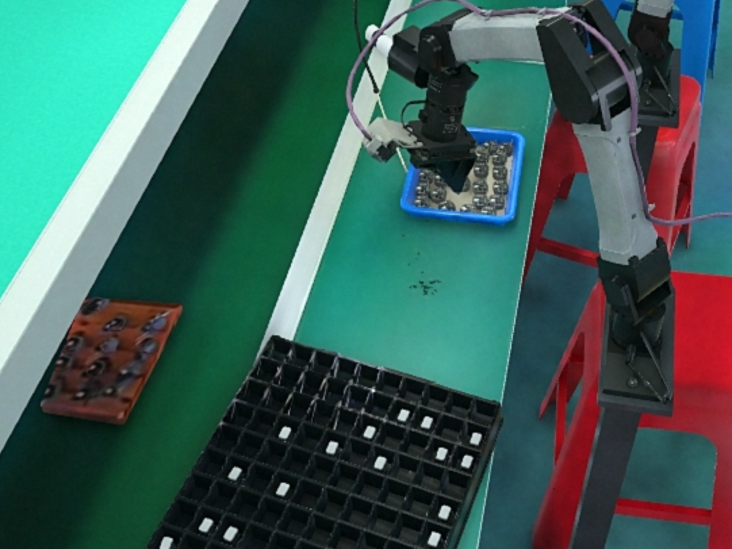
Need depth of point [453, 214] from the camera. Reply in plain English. 1.59 m from the camera.
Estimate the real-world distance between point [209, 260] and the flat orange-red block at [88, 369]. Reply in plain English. That's roughly 0.26 m.
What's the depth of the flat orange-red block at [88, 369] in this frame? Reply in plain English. About 1.43 m from the camera.
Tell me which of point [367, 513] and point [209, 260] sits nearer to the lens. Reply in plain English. Point [367, 513] is the nearer one.
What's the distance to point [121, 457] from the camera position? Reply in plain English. Close to 1.34 m.
